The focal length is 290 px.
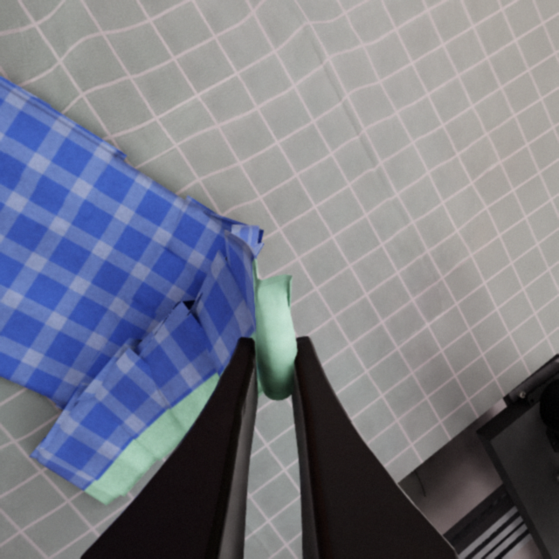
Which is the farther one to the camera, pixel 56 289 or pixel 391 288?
pixel 391 288

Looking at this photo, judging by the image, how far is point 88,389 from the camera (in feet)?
0.763

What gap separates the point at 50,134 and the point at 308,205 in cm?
25.1

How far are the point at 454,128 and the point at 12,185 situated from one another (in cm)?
46.8

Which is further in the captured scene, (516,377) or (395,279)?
(516,377)

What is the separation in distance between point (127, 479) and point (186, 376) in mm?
131

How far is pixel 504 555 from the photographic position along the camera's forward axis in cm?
41.7

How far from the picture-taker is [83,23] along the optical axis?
0.270 metres

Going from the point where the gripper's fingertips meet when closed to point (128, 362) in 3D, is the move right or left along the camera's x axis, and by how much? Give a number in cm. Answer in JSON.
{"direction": "left", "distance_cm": 11.4}

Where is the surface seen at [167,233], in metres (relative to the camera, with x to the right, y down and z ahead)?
(-0.111, -0.045, 0.287)

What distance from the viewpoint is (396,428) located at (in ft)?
1.174

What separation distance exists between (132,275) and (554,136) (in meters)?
0.539

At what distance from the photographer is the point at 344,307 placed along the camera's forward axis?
336 mm

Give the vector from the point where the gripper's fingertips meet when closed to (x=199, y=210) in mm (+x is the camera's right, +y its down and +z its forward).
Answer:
(-75, -94, 170)

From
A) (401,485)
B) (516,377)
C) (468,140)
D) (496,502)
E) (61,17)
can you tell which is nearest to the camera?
(61,17)

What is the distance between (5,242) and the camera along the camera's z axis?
0.265m

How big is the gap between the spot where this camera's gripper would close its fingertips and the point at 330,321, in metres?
0.233

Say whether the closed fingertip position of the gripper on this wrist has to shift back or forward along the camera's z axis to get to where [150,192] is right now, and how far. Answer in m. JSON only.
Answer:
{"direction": "forward", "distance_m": 0.169}

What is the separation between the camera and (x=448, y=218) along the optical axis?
1.163ft

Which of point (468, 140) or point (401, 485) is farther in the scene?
point (401, 485)

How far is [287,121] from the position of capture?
1.020 ft

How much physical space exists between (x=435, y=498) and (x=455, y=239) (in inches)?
18.53

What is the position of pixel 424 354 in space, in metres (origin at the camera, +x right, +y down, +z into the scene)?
(0.178, 0.092, 0.359)

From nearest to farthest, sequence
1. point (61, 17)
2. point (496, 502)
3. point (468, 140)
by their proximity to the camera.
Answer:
point (61, 17) < point (468, 140) < point (496, 502)

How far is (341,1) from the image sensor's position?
1.030 ft

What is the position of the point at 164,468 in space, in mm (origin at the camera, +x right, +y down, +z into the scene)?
(-24, 39, 61)

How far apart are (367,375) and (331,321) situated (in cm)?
8.0
